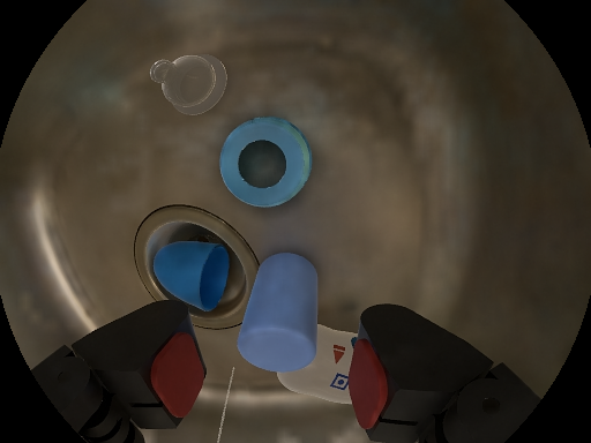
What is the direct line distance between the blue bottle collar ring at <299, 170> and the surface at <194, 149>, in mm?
69 millimeters.
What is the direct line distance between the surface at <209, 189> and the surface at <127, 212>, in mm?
78 millimeters.
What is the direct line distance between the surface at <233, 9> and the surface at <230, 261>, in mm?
187 millimeters.
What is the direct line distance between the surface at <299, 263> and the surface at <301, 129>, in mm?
79 millimeters.
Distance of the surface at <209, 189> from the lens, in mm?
123 millimeters.
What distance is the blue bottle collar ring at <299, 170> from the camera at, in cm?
9.6 centimeters.
